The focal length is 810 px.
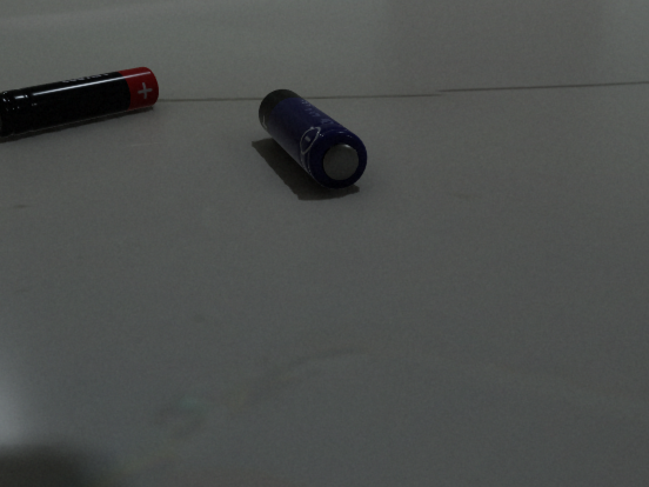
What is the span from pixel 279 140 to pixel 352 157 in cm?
2.6

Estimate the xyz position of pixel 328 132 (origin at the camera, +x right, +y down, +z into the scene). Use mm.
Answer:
(1, -19, 135)

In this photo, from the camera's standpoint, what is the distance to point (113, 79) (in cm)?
20.0

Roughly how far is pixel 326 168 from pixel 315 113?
1.7 centimetres

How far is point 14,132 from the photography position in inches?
7.27

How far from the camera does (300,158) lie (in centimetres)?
14.2

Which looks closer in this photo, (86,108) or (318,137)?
(318,137)

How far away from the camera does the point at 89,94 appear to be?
194 mm

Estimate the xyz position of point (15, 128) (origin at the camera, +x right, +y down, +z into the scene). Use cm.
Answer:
(-7.1, -2.6, 18.4)

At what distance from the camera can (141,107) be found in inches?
8.23

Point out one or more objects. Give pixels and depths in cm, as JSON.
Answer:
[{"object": "blue battery", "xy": [310, 132], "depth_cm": 13.9}]

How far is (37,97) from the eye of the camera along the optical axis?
0.186 metres

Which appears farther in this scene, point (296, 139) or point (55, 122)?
point (55, 122)

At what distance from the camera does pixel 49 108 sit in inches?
7.38

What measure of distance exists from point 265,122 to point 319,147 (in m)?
0.035

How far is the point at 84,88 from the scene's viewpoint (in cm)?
19.4
